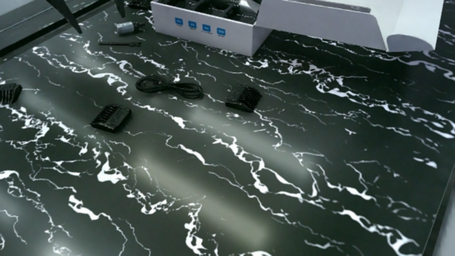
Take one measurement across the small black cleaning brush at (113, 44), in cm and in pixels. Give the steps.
True size ≈ 8.0 cm
Edge pixels: (98, 44), (140, 44)
Size in pixels = 140 − 98 = 42 px
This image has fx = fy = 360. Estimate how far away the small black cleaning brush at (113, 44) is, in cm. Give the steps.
Distance = focal length × true size / size in pixels = 360 × 8.0 / 42 = 68.6 cm
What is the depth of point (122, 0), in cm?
54.1
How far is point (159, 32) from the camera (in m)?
0.701
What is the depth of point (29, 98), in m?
0.572
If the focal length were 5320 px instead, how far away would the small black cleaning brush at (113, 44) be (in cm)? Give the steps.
Distance = focal length × true size / size in pixels = 5320 × 8.0 / 42 = 1013.3 cm
